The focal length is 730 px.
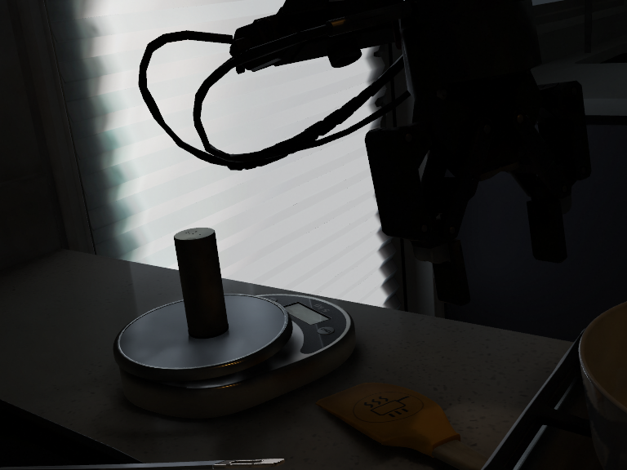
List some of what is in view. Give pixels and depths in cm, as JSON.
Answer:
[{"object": "yellow spatula", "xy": [365, 406], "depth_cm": 51.2}, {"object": "silver kitchen scale", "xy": [220, 378], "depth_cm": 53.7}, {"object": "salt shaker", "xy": [201, 257], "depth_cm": 54.8}]

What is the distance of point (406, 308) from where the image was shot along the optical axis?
201.5cm

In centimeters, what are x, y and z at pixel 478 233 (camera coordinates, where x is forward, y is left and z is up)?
(188.1, -42.7, 0.3)

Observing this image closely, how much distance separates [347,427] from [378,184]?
0.202 m

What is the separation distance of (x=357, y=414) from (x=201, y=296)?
149mm

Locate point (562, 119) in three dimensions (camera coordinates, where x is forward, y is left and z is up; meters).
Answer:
(0.431, -0.147, 0.068)

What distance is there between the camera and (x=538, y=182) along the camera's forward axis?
43.9cm

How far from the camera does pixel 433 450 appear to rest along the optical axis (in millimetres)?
452

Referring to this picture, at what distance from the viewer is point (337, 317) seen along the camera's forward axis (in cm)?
63.4

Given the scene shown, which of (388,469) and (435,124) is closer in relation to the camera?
(435,124)

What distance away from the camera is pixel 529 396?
1.719 ft

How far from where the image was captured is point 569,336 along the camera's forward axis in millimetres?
1822

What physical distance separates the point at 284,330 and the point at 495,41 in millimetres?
292

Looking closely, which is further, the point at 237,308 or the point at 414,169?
the point at 237,308

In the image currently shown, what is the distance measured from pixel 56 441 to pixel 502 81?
0.355 metres

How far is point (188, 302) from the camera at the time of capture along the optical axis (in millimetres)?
562

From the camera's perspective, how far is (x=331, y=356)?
0.575 m
